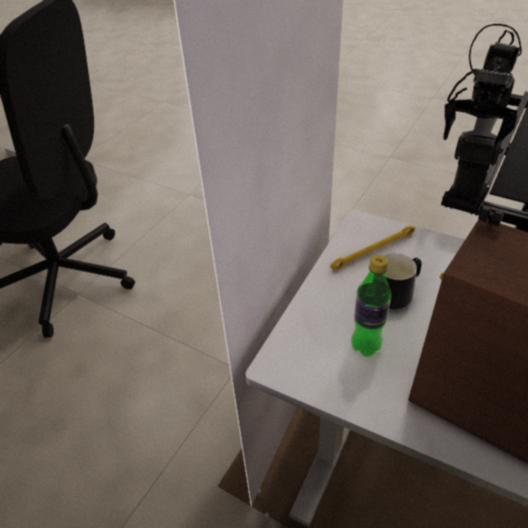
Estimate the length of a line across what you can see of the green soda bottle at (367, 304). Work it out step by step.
True size ≈ 6.0 cm
Edge pixels: (355, 303), (389, 308)
Size in the image = √((389 - 355)² + (308 - 303)²) = 34 px
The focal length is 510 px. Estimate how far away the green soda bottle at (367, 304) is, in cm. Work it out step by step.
Depth = focal length × true size / size in the image = 510 × 6.0 / 34 = 90.0 cm
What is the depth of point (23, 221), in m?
1.752
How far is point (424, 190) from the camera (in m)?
2.585
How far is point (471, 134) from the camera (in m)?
1.252
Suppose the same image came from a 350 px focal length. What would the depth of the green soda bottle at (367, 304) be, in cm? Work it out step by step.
Depth = focal length × true size / size in the image = 350 × 6.0 / 34 = 61.8 cm
